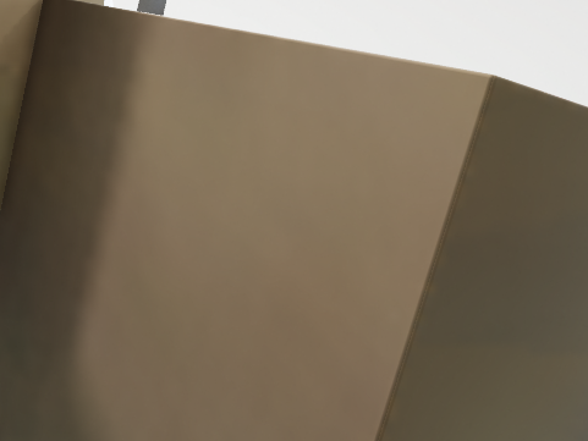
Question: For this image, determine the depth of the point at [0, 209]. Roughly is fine.
Answer: 40 in

Question: what is distance between the point at [351, 439] and the point at [225, 204]
Roughly is fine.
Answer: 9 in

Question: What's the camera's distance to the point at [139, 411]? Roughly is fine.
Answer: 30 in

